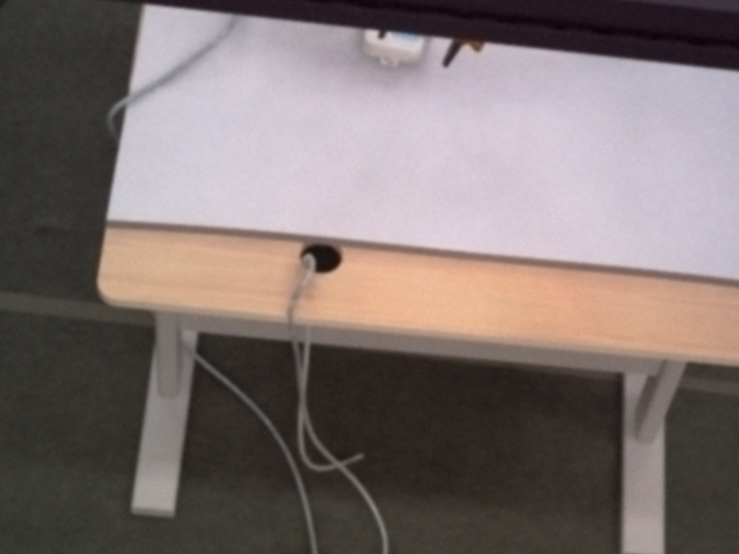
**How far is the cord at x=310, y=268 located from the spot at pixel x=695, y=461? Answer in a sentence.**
I get 0.88 m.

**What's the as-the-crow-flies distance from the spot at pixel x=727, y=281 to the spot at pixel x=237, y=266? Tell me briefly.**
About 0.57 m, straight-line.

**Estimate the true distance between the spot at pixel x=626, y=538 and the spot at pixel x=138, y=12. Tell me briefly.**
Best guess: 1.15 m.

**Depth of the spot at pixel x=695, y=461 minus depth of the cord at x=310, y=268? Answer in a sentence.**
The spot at pixel x=695, y=461 sits 0.64 m further back.

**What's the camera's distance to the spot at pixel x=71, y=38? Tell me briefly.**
About 3.37 m from the camera.

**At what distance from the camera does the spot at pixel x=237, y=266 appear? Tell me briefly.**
Somewhere near 2.46 m.

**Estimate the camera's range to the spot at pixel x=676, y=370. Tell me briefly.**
About 2.85 m from the camera.

